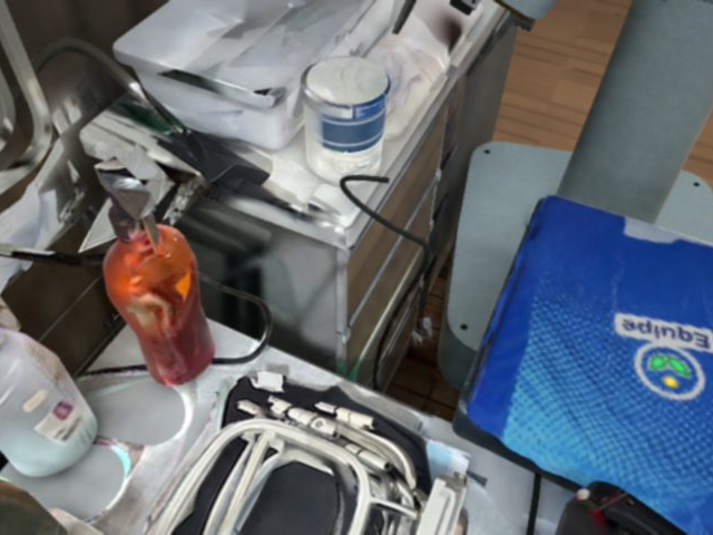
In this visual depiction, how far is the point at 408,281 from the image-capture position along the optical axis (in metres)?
1.194

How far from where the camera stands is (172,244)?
21.05 inches

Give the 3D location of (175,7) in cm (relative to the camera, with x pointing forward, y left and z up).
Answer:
(79.2, 22.4, 32.2)

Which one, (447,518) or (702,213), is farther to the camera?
(702,213)

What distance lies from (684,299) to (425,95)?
15.98 inches

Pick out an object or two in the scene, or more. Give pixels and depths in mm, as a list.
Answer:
- embroidery hoop [164,527]: 480 mm
- drawer [343,344]: 897 mm
- white spray bottle [17,365]: 485 mm
- red-orange spray bottle [185,342]: 598 mm
- jar lid [368,91]: 651 mm

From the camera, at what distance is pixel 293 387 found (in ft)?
1.945

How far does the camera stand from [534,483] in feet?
1.880

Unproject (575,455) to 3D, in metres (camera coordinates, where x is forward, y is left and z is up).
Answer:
(0.522, -0.178, -0.152)

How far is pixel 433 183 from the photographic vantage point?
107.0 centimetres

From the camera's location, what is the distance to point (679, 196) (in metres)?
1.307

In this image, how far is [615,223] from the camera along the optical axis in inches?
26.83

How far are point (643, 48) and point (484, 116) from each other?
542mm

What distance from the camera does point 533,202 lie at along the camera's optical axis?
128.6 centimetres

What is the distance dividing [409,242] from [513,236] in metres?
0.257

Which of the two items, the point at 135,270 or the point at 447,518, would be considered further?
the point at 135,270

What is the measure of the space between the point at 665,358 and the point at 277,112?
468mm
